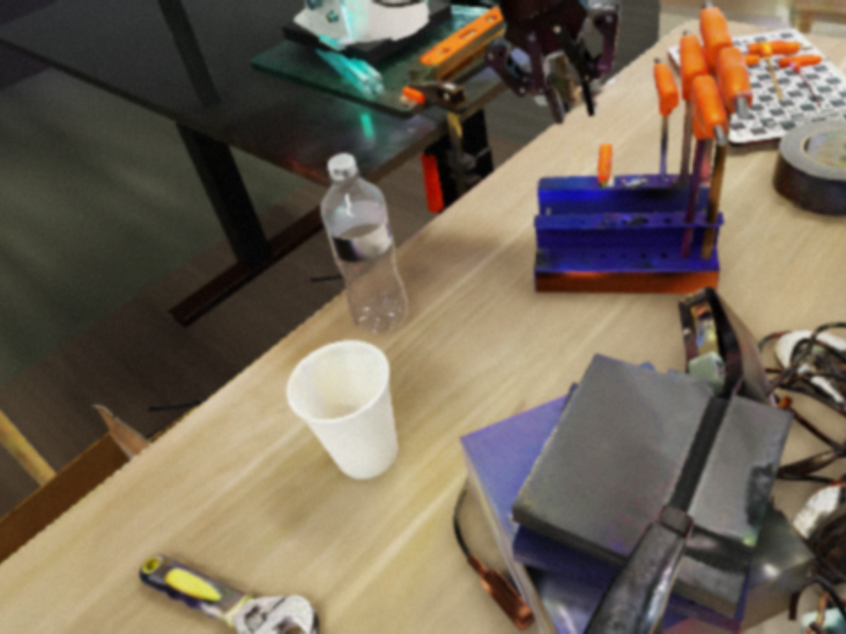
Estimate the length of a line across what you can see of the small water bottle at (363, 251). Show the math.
Actual span: about 6.3 cm
Endpoints: (334, 259), (394, 244)
Apparent span = sqrt((394 - 334)^2 + (259 - 244)^2) = 62 px
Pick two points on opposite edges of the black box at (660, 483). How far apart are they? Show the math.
Actual span: about 14.6 cm
Endpoints: (543, 448), (764, 515)
Apparent span = sqrt((764 - 543)^2 + (515 - 448)^2) = 231 px
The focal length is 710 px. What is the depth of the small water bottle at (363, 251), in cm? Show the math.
Depth = focal length * actual span / apparent span = 710 * 6.3 / 62 = 72.1 cm
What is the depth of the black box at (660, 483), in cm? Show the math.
Depth = focal length * actual span / apparent span = 710 * 14.6 / 231 = 44.9 cm
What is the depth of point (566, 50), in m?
0.674
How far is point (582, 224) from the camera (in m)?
0.738
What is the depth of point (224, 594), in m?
0.572
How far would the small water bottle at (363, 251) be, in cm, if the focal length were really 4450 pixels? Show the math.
Depth = focal length * actual span / apparent span = 4450 * 6.3 / 62 = 452.2 cm
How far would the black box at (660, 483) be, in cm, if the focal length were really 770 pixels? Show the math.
Depth = focal length * actual span / apparent span = 770 * 14.6 / 231 = 48.7 cm
